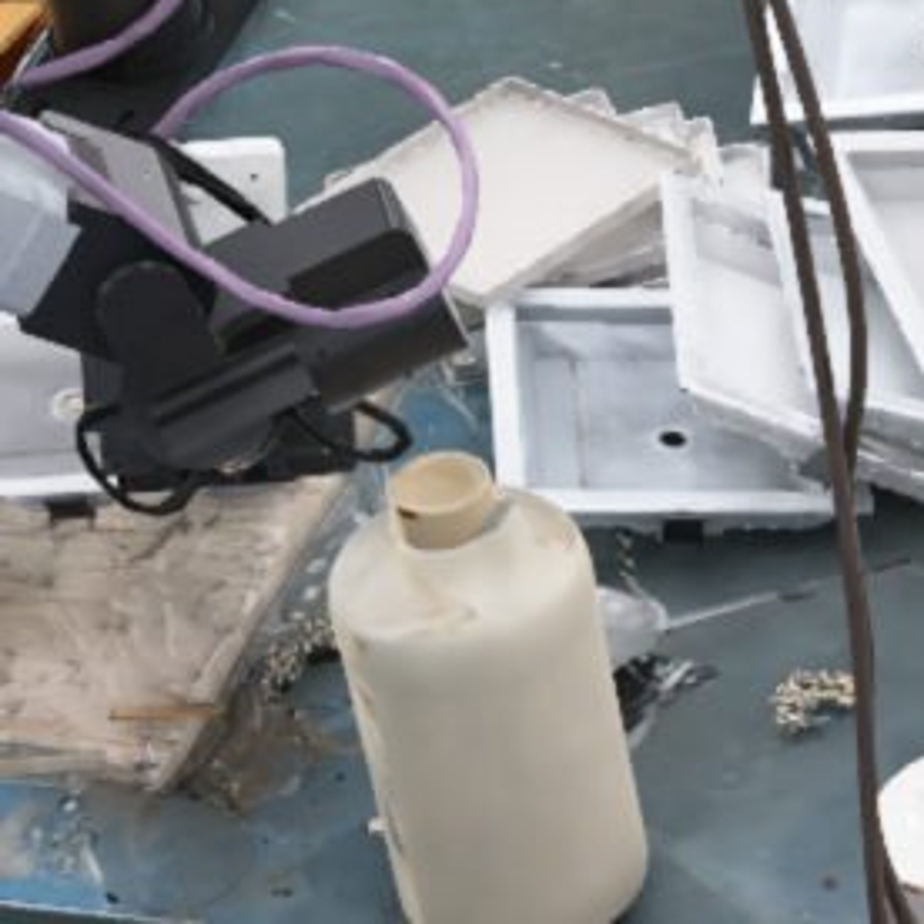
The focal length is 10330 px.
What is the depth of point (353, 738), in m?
4.00
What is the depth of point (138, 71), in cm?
434.3
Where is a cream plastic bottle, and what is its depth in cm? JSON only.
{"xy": [443, 641], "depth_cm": 379.1}
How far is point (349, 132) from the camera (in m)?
4.33
